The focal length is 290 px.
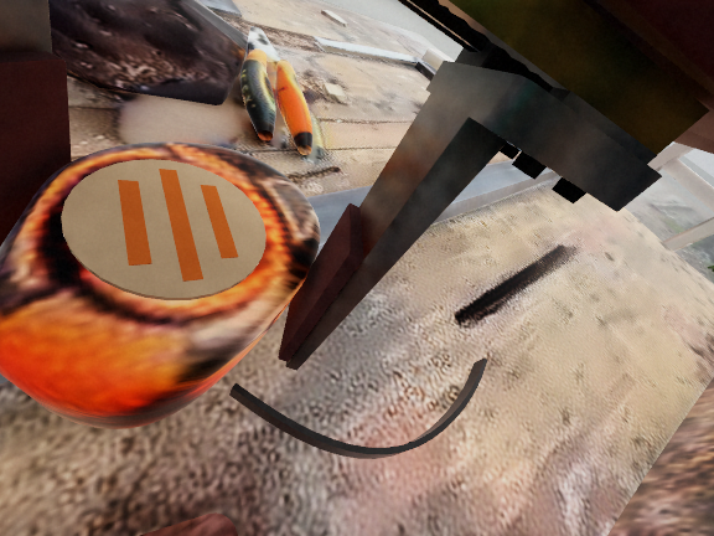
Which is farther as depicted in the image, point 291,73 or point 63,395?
point 291,73

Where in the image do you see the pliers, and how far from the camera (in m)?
[251, 89], 0.229 m

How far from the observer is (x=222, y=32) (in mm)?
255

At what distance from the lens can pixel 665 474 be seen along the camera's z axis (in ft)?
0.655

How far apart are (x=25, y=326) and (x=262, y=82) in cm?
25.9

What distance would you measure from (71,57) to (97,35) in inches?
1.02

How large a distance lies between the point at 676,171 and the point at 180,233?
5.201ft

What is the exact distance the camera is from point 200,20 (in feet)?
0.788

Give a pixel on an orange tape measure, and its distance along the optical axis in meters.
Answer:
(200, 258), 0.062 meters

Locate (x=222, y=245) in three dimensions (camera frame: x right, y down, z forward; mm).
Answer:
(-33, -6, 67)

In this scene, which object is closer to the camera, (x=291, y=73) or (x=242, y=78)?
(x=242, y=78)

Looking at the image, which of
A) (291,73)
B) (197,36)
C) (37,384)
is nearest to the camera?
(37,384)

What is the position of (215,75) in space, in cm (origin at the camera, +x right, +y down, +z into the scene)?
(-11.9, -15.9, 22.9)

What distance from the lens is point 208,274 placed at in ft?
0.200

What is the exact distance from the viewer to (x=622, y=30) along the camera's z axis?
37 millimetres

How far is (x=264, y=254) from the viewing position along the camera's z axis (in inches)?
2.93

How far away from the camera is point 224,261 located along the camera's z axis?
2.56 inches

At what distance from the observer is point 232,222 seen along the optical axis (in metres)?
0.072

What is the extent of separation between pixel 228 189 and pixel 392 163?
0.148ft
